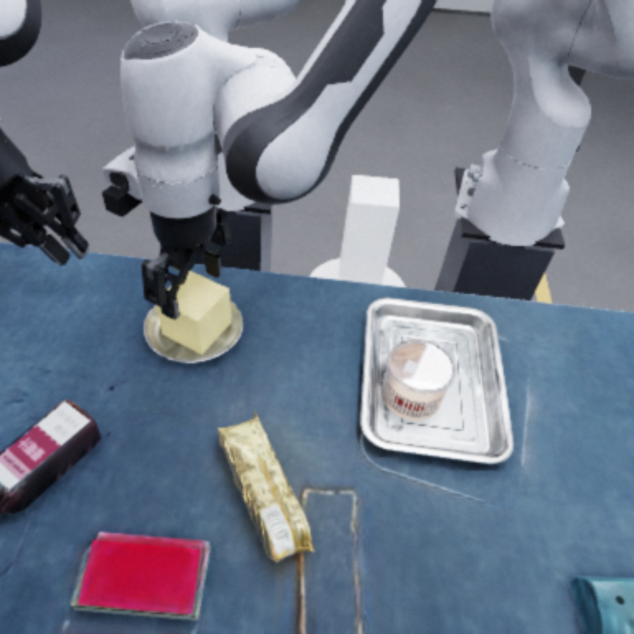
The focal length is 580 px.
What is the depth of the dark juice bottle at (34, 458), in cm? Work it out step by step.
True size ≈ 6.5 cm
Edge pixels: (16, 438), (55, 481)
Apparent size = √((55 − 16)² + (481 − 438)²) = 58 px
Distance from the camera = focal length × true size ÷ apparent size = 580 × 6.5 ÷ 58 = 65.0 cm
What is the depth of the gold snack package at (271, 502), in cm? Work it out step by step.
True size ≈ 15.5 cm
Edge pixels: (235, 424), (294, 552)
Apparent size = √((294 − 235)² + (552 − 424)²) = 141 px
Distance from the camera = focal length × true size ÷ apparent size = 580 × 15.5 ÷ 141 = 63.8 cm
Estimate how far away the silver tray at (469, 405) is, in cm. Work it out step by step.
True size ≈ 18.4 cm
Edge pixels: (363, 376), (505, 384)
Apparent size = √((505 − 363)² + (384 − 376)²) = 142 px
Distance from the camera = focal length × true size ÷ apparent size = 580 × 18.4 ÷ 142 = 75.2 cm
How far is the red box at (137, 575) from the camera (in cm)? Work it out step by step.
True size ≈ 12.1 cm
Edge pixels: (84, 571), (204, 581)
Apparent size = √((204 − 84)² + (581 − 571)²) = 120 px
Distance from the camera = focal length × true size ÷ apparent size = 580 × 12.1 ÷ 120 = 58.5 cm
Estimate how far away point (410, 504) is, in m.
0.656
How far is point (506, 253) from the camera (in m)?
0.986
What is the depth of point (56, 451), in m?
0.631
